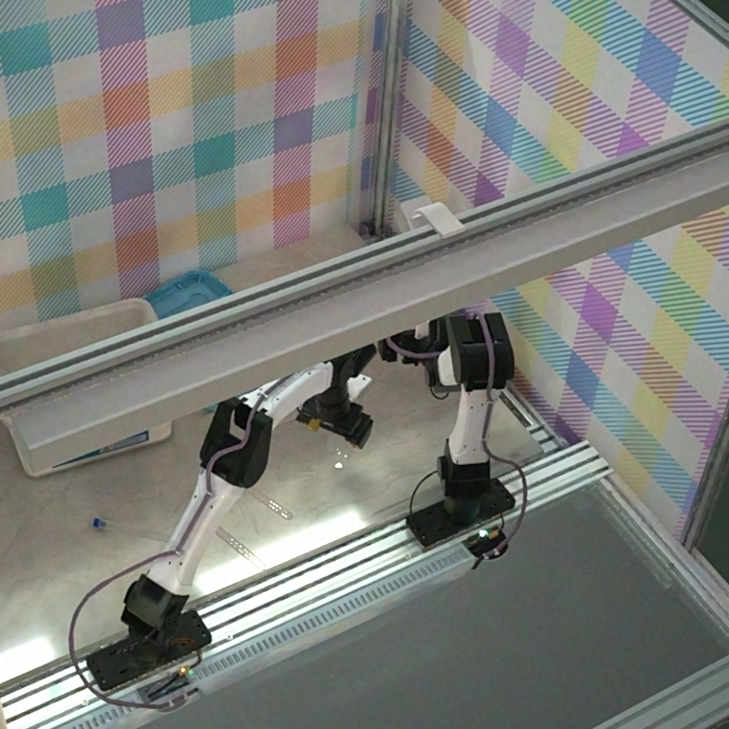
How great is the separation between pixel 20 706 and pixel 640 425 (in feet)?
3.814

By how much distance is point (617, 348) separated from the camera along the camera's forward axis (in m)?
2.650

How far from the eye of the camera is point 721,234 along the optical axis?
2.288 m

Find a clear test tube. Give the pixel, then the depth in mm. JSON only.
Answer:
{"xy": [130, 531], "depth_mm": 2620}

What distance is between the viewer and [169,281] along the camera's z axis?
3.068 metres

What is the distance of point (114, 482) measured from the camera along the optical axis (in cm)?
270.8

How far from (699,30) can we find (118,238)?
124.1 centimetres

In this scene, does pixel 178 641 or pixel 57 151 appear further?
pixel 57 151

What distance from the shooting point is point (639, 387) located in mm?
2631

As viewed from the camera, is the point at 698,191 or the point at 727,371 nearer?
the point at 698,191

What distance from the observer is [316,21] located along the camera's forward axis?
2.816 meters

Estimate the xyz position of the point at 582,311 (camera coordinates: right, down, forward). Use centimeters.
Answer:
(39.4, -9.5, 270.9)

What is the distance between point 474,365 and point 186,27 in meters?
0.824

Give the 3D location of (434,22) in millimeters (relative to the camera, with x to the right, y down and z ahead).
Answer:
(131, -643, 2813)

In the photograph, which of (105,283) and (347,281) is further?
(105,283)

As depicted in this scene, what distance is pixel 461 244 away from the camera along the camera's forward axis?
174.9cm

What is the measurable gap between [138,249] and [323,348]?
1.386 metres

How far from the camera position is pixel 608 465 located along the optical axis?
9.223 ft
